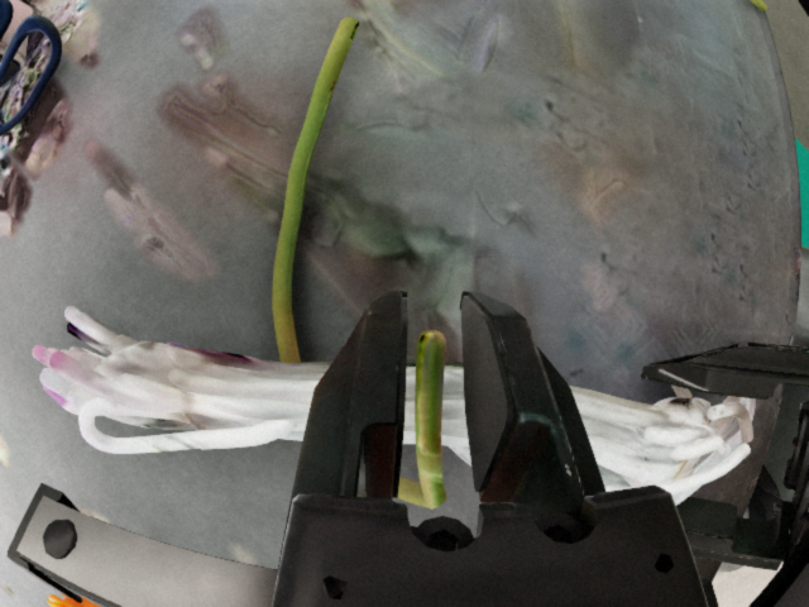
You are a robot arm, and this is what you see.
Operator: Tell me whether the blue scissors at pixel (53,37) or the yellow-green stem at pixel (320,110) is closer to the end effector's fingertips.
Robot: The yellow-green stem
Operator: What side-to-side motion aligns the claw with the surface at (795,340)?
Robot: Right 35.0 cm
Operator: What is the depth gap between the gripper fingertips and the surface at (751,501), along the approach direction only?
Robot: Approx. 0.7 cm
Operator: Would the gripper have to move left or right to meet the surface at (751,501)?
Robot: Right
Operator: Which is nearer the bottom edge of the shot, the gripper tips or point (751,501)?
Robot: Point (751,501)
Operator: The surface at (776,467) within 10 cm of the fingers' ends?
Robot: No
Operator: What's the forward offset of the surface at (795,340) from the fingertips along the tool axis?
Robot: Approx. 9.9 cm
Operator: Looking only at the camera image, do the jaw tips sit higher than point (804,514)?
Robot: Yes
